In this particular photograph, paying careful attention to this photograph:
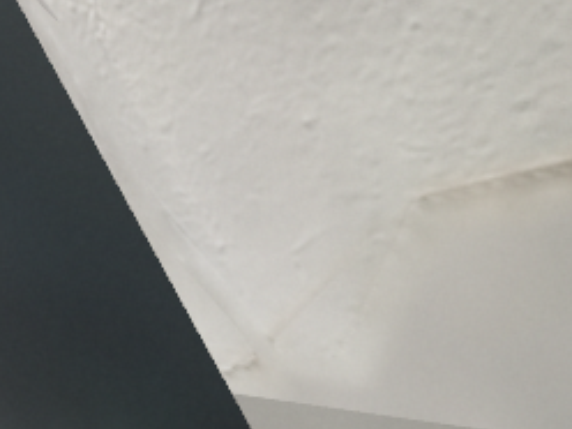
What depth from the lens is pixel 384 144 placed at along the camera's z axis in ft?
1.73

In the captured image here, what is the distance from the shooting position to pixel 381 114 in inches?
20.24

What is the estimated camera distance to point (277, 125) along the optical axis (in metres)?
0.58

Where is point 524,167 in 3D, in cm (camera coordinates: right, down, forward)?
(12.8, -2.5, 46.6)

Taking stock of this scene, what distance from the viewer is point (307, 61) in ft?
1.74

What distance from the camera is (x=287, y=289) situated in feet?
2.20

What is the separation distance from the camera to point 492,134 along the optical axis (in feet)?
1.54

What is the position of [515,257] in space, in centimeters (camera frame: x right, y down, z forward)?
(13.3, 2.5, 50.6)

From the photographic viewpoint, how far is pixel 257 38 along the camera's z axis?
54.7 cm

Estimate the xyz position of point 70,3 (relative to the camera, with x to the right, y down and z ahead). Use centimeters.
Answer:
(-13.9, -14.3, 64.7)

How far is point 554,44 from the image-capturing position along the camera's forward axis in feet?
1.36

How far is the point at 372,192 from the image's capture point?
555 mm
